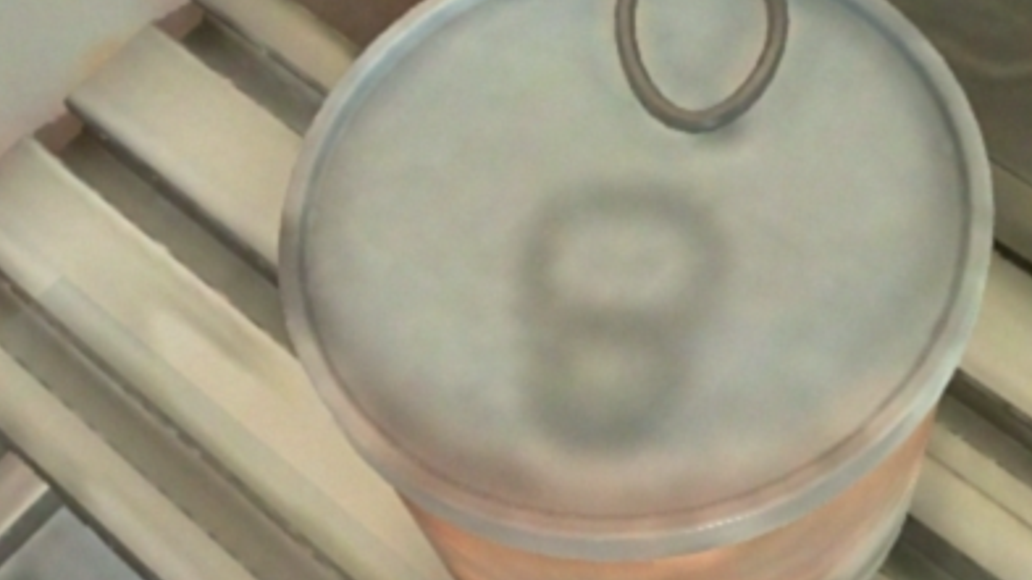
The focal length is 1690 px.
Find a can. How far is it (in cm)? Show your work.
Location: (741, 198)
Edges: (291, 168), (940, 399)
Apparent span = sqrt((940 - 291)^2 + (399 - 168)^2) = 689 px
Actual span ≈ 7.9 cm
Distance = focal length * actual span / apparent span = 1690 * 7.9 / 689 = 19.4 cm
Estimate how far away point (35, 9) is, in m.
0.278
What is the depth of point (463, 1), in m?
0.205
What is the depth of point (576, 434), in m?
0.182
